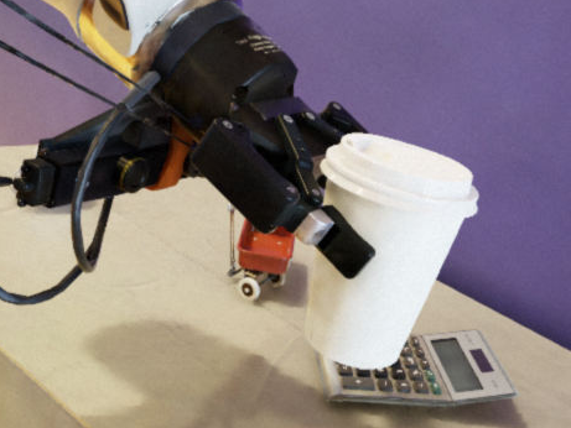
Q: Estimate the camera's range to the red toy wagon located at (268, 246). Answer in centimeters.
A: I'd estimate 80.4 centimetres.
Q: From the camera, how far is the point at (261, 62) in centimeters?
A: The camera is 47.9 centimetres from the point at (261, 62).
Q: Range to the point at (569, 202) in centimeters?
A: The point at (569, 202) sits about 78.8 centimetres away.
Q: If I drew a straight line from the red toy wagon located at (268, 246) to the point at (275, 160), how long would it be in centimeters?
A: Best guess: 33.6 centimetres.
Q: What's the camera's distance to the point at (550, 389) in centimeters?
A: The point at (550, 389) sits about 69.5 centimetres away.
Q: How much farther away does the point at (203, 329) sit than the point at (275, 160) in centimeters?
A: Roughly 20.8 centimetres.
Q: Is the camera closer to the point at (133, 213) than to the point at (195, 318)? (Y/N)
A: N.
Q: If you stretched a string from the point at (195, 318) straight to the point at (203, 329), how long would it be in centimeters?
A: The distance is about 1.9 centimetres.
